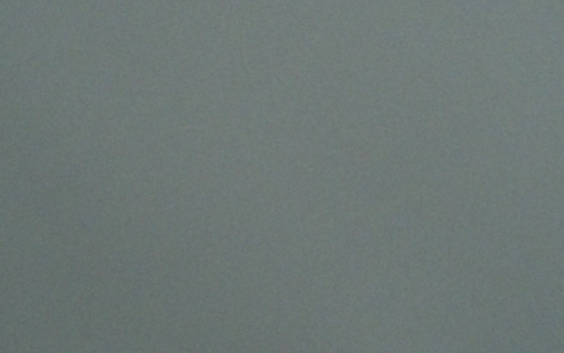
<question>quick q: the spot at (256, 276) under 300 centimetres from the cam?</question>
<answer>yes</answer>
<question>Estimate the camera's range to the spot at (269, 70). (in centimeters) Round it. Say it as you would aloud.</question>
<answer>one hundred nine centimetres</answer>
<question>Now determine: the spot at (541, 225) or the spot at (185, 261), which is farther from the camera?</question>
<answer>the spot at (185, 261)</answer>
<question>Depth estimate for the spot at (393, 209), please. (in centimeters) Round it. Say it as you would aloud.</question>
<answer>one hundred nine centimetres</answer>
